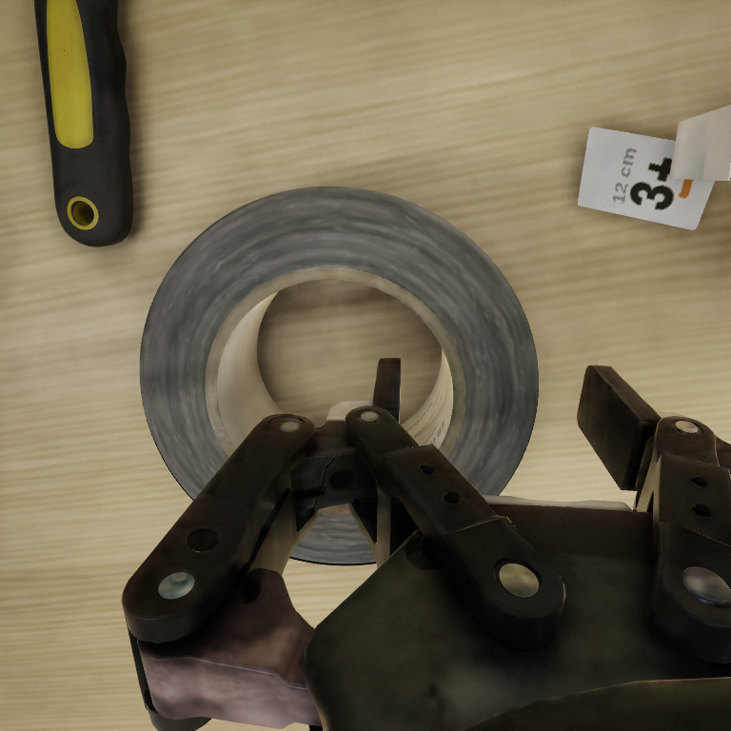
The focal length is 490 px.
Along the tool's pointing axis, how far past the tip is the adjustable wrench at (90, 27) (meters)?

Estimated 0.028 m.

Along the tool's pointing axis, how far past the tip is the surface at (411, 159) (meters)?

Estimated 0.039 m.

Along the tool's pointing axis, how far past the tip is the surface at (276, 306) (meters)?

Estimated 0.034 m.

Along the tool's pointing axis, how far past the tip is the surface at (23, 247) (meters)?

Estimated 0.036 m.

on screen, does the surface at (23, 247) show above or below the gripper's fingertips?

In the shot, the surface at (23, 247) is above the gripper's fingertips.

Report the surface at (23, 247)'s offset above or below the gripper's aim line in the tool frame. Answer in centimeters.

It's 3.6 cm up.

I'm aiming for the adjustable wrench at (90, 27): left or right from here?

The adjustable wrench at (90, 27)? left.

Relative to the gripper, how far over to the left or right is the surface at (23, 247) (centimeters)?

18.0 cm left or so.

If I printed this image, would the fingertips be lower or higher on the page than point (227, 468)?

In the image, the fingertips appear higher than point (227, 468).

